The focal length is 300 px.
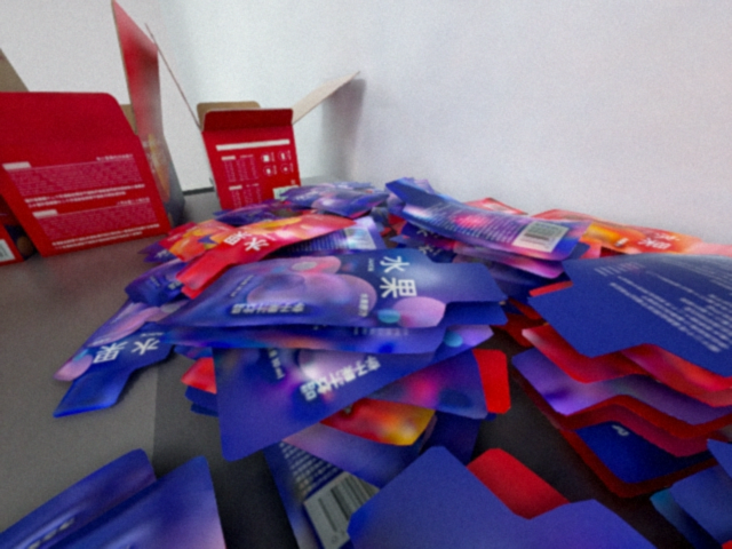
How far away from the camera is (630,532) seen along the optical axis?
62 millimetres

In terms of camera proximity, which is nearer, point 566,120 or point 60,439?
point 60,439

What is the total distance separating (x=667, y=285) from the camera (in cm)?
11.8

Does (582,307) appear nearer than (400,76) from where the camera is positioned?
Yes

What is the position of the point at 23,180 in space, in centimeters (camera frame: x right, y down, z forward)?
(-40.0, -11.0, 34.8)

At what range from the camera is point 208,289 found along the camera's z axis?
0.145m

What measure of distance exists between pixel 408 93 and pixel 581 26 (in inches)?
10.05

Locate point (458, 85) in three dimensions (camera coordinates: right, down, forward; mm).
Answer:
(123, -253, 398)

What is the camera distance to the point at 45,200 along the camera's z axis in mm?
364

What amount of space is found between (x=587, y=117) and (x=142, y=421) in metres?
0.421

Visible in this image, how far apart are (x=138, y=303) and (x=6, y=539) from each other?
0.176 m

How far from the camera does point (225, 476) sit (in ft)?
0.430

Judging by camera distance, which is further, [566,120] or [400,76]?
[400,76]

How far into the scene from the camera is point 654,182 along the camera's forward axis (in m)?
0.256

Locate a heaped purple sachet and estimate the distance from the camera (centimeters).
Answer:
(558, 235), 17.6 centimeters

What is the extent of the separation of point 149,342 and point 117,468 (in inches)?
3.97

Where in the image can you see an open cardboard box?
(247, 158)

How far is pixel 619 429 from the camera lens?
12.5 cm

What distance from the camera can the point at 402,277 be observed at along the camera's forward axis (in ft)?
0.457
